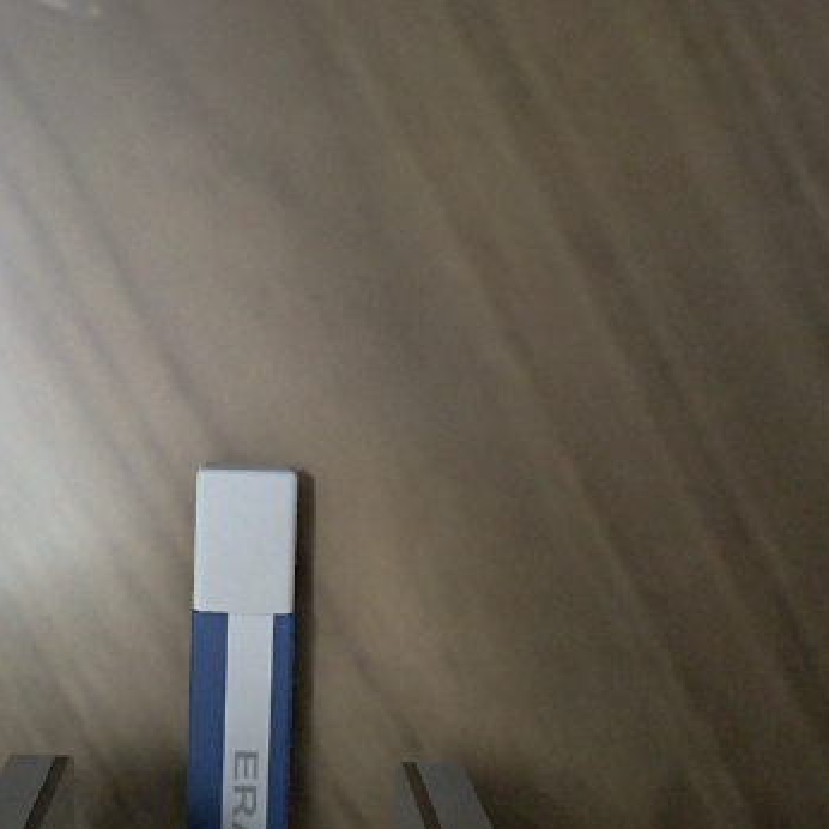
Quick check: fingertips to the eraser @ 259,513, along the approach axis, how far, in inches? 0.6 in forward.
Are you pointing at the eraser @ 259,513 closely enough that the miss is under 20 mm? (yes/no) No.
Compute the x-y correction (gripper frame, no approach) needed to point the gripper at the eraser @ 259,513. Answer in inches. 0.1 in right and 1.4 in up.
